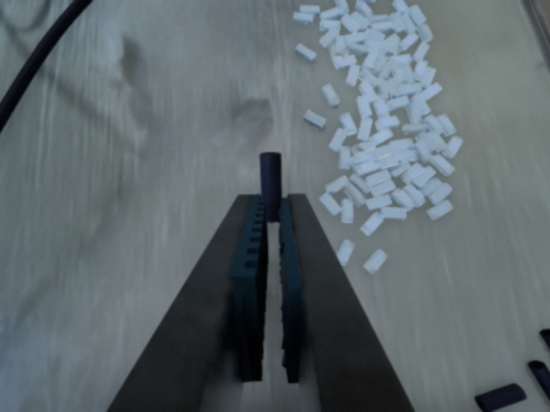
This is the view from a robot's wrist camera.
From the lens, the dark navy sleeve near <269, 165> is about 0.061 meters away.
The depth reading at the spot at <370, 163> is 0.121 meters.
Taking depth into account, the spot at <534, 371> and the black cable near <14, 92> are 0.307 meters apart.
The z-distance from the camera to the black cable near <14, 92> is 0.130 meters.
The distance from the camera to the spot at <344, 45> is 0.136 meters.
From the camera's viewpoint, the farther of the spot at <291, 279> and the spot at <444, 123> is the spot at <444, 123>.
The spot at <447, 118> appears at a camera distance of 0.126 meters.
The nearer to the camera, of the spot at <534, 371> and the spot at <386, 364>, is the spot at <386, 364>.
